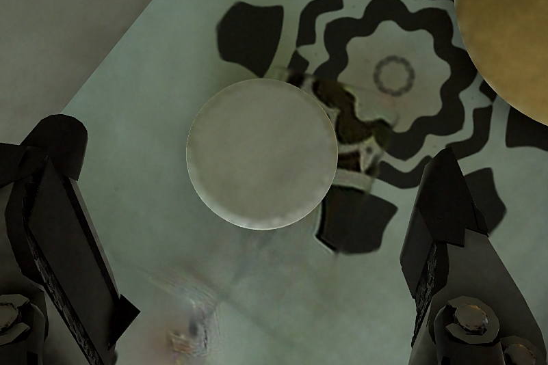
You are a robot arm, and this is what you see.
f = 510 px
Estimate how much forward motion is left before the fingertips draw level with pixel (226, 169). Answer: 2.6 cm
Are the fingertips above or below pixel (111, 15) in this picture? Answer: below
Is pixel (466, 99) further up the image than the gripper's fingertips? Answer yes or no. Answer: yes
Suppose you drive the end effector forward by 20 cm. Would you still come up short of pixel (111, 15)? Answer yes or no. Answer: no
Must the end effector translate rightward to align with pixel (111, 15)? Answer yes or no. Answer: no
